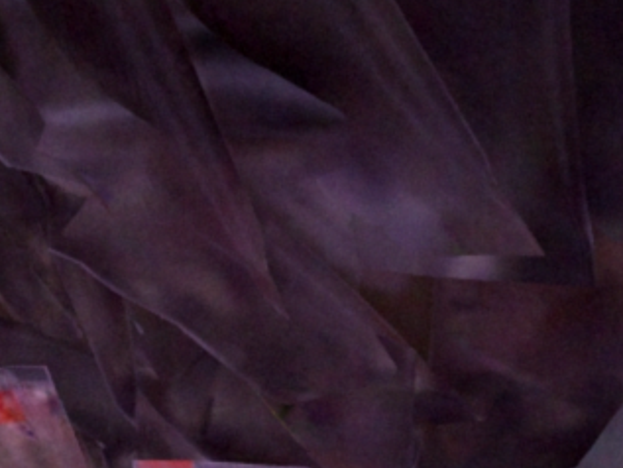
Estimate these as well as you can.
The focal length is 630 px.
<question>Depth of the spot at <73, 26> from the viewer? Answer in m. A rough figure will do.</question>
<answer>It's about 0.08 m away.</answer>
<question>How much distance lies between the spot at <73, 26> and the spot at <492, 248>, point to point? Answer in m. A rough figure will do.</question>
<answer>approx 0.06 m</answer>
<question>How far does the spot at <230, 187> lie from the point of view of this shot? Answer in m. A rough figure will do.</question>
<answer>The camera is 0.08 m from the spot at <230, 187>.</answer>
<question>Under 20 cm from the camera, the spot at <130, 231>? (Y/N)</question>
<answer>Y</answer>
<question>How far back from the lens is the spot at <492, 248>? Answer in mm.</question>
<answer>Roughly 89 mm from the viewpoint.</answer>
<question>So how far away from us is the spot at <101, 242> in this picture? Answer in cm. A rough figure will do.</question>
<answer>It's about 10 cm away.</answer>
